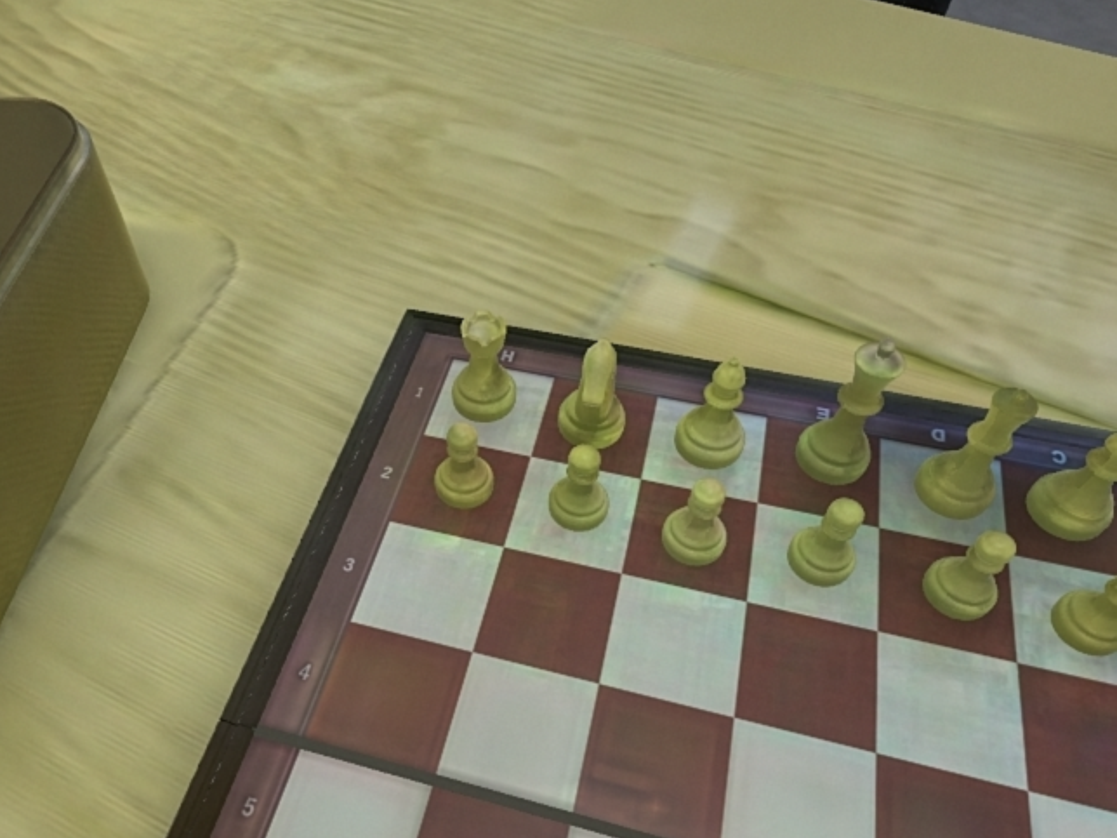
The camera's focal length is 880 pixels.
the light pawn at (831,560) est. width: 11mm
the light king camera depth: 194mm
